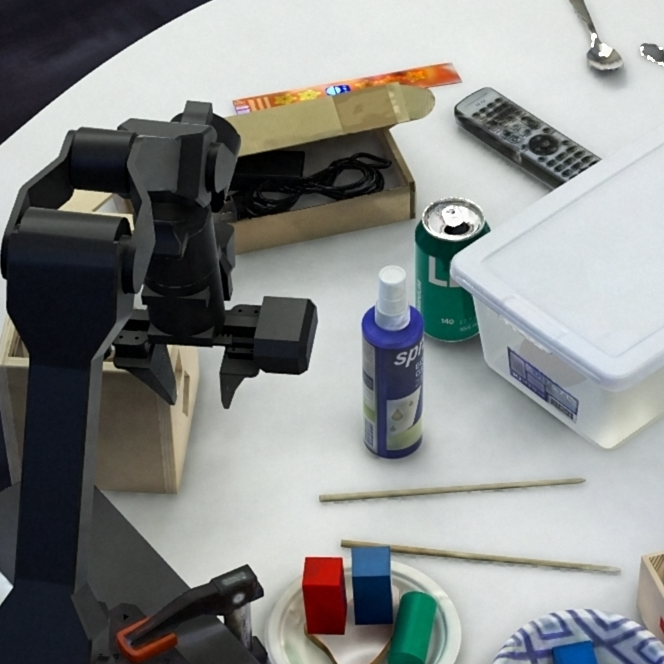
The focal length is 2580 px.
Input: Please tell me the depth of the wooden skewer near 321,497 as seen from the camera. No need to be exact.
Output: ~7 feet
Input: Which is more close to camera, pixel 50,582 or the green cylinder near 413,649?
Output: pixel 50,582
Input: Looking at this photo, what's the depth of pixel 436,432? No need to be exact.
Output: ~7 feet
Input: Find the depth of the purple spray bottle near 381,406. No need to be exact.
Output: ~7 feet
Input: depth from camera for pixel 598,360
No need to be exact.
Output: ~7 feet
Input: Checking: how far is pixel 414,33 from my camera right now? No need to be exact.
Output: ~8 feet
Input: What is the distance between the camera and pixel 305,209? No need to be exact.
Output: ~8 feet
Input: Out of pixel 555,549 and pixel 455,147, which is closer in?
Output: pixel 555,549
